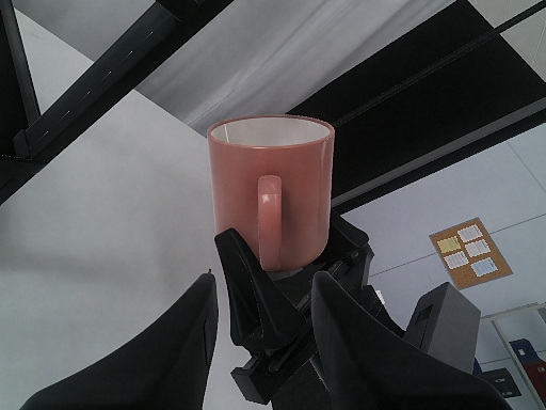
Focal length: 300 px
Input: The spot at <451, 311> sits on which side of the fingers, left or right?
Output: The spot at <451, 311>? right.
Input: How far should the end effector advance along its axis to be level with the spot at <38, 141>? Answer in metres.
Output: Estimated 0.089 metres.
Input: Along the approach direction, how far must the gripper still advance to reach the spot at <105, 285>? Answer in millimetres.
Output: Around 228 millimetres forward.
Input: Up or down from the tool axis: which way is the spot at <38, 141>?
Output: You'd move up.
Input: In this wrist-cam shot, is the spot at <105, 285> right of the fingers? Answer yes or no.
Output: no
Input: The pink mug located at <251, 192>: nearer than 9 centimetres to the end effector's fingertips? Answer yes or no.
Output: yes
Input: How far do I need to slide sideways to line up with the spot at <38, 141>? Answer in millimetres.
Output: From here, 140 millimetres left.
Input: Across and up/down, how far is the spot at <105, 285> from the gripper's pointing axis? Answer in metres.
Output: You'd move 0.207 metres left and 0.152 metres down.
